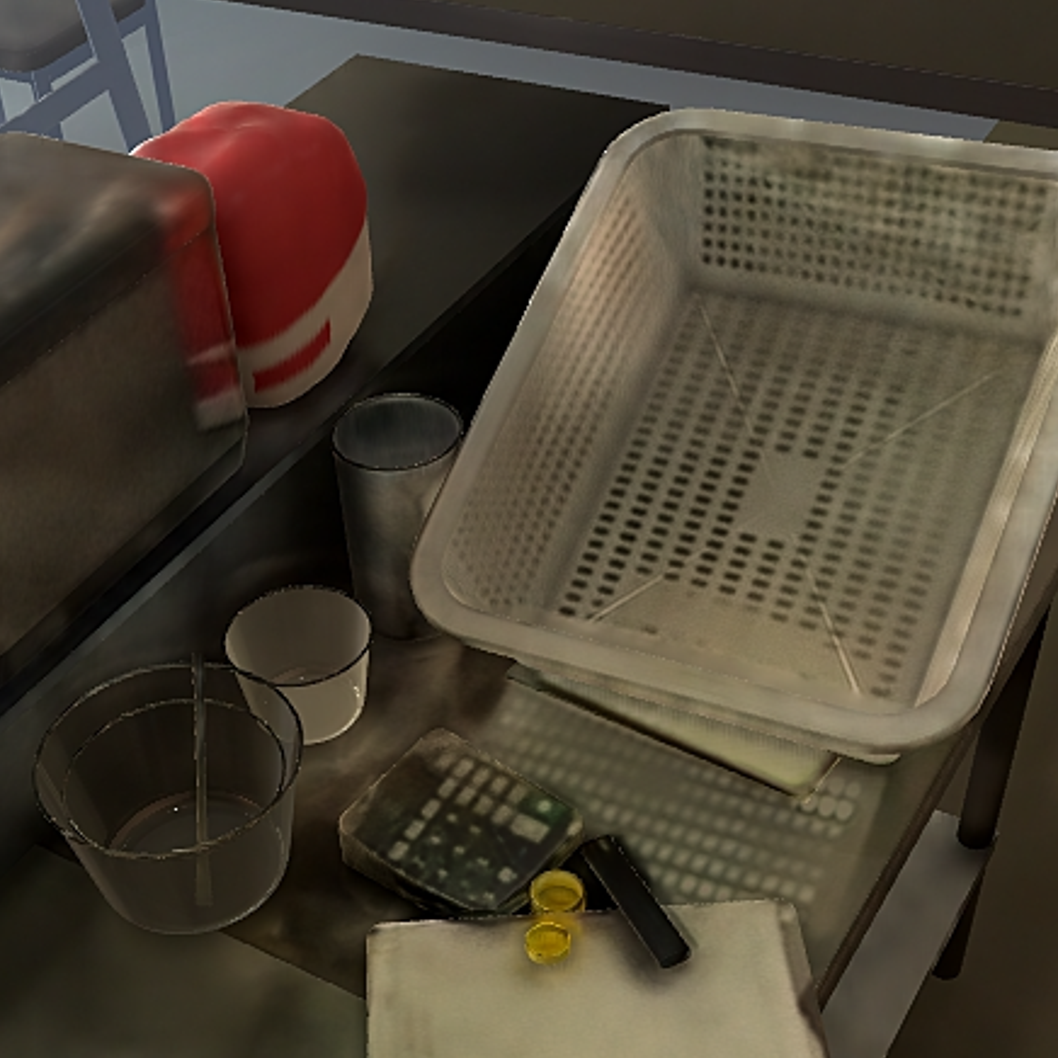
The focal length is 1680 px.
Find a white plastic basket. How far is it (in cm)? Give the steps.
Position in the image: (899, 353)
Edge pixels: (524, 312), (1055, 498)
Apparent span = sqrt((1055 - 524)^2 + (498 - 312)^2) = 563 px
Real span ≈ 38.6 cm
Distance from the camera = focal length * real span / apparent span = 1680 * 38.6 / 563 = 115.2 cm
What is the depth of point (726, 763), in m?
1.159
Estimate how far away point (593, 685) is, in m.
1.228
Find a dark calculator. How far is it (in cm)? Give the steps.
Position in the image: (481, 848)
Edge pixels: (375, 783), (533, 881)
Apparent span = sqrt((533 - 375)^2 + (881 - 783)^2) = 186 px
Real span ≈ 12.7 cm
Distance from the camera = focal length * real span / apparent span = 1680 * 12.7 / 186 = 114.7 cm
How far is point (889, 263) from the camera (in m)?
1.258
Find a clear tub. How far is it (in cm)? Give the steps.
Position in the image: (132, 736)
Edge pixels: (167, 662), (167, 933)
Apparent span = 933 - 662 = 271 px
Real span ≈ 18.3 cm
Distance from the camera = focal length * real span / apparent span = 1680 * 18.3 / 271 = 113.4 cm
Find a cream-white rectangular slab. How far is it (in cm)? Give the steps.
Position in the image: (571, 1022)
Edge pixels: (369, 1056), (827, 1046)
Apparent span = sqrt((827 - 369)^2 + (1056 - 1046)^2) = 458 px
Real span ≈ 26.6 cm
Distance from the camera = focal length * real span / apparent span = 1680 * 26.6 / 458 = 97.6 cm
